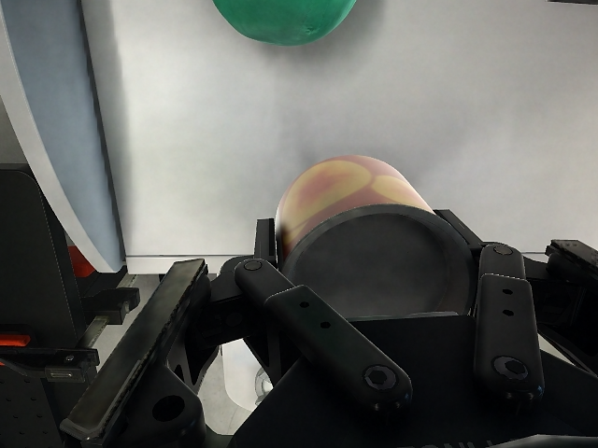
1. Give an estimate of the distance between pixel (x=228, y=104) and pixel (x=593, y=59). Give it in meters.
Around 0.181 m
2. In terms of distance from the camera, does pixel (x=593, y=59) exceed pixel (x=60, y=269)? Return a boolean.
False
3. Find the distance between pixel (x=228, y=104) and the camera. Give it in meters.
Around 0.196 m
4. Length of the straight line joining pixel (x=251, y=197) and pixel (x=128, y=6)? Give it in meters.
Around 0.104 m
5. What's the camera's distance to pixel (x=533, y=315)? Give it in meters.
Around 0.091 m
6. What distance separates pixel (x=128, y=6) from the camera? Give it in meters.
Around 0.177 m
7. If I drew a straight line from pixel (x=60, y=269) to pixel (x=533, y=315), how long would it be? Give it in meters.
Around 0.394 m
